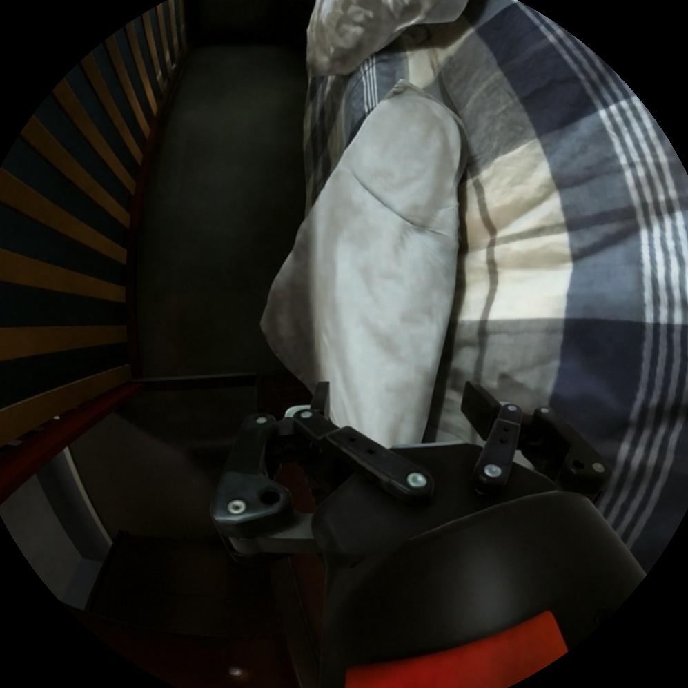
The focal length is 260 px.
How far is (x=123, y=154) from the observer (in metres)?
0.572

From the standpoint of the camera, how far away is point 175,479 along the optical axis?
996 mm

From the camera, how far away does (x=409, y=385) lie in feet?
0.762

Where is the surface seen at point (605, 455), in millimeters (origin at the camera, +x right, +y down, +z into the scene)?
(153, 65, 90)

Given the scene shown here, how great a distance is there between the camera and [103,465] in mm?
858

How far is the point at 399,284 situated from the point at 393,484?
18.8 cm

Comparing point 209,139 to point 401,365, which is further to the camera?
point 209,139

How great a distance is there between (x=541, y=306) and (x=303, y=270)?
0.299 meters

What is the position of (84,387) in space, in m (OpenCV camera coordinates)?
(-0.750, 0.128, 0.494)

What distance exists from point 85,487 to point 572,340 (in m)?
1.912

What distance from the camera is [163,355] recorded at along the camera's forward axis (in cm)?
95.1

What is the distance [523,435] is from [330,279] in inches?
9.91

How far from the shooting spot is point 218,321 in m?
1.017

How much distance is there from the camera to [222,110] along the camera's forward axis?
873mm

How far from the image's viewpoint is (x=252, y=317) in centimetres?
106.1

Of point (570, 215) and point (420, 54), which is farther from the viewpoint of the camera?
point (420, 54)
